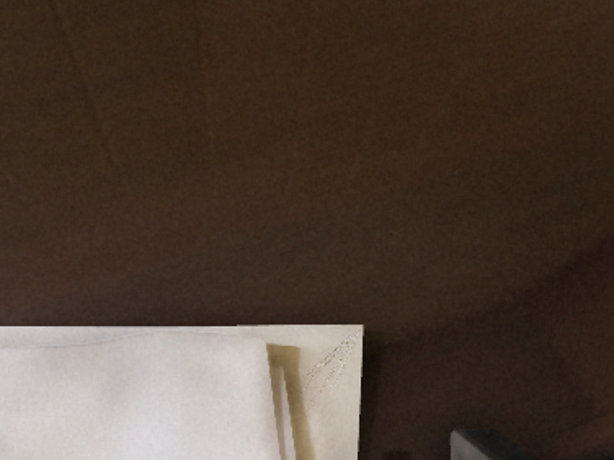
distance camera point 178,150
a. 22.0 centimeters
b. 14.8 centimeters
b

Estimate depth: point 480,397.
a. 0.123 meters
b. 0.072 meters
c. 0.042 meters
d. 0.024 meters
a

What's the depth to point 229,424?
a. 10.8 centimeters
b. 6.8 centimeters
a

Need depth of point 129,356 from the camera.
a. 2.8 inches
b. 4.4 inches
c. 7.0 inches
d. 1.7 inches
b

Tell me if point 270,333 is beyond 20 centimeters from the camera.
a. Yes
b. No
b

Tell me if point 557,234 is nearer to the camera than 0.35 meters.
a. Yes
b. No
a

